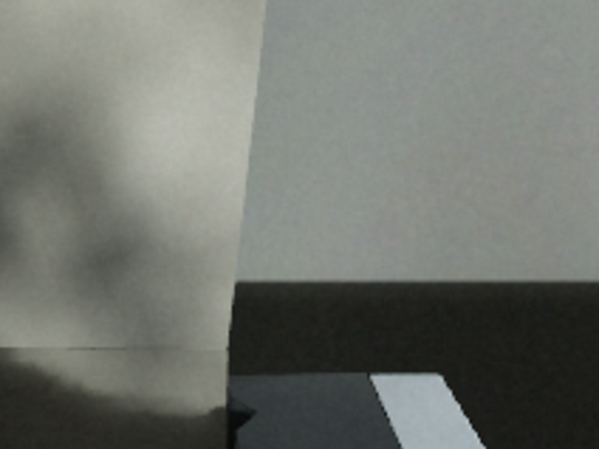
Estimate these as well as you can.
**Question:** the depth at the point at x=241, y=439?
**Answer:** 66 millimetres

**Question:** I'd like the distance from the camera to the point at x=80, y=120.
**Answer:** 76 millimetres

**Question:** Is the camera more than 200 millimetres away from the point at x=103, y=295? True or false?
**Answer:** False

